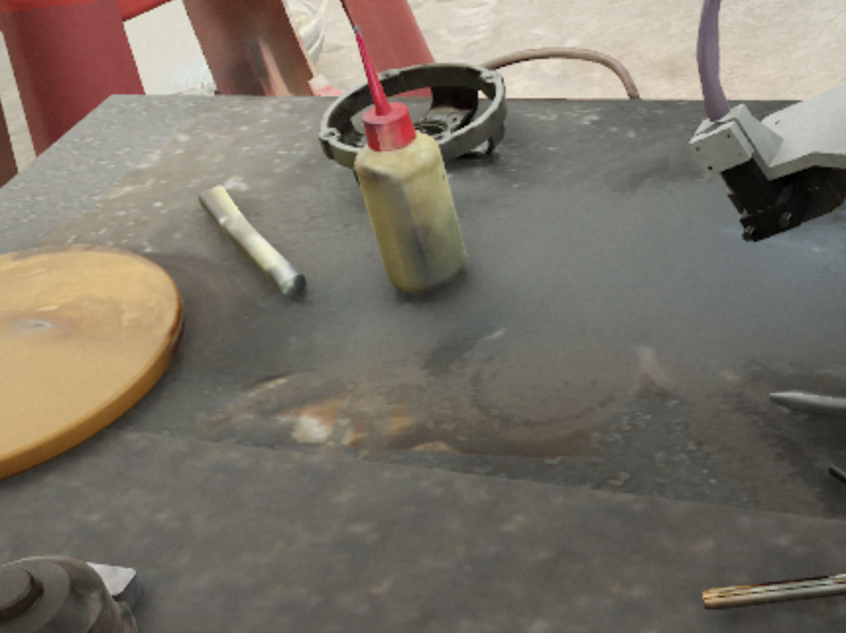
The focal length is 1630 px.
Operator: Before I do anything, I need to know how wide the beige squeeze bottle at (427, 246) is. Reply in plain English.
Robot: Roughly 4.2 cm.
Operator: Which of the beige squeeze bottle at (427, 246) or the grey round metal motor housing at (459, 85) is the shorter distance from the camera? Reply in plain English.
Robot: the beige squeeze bottle
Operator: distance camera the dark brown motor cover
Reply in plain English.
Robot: I'd estimate 62.1 cm.
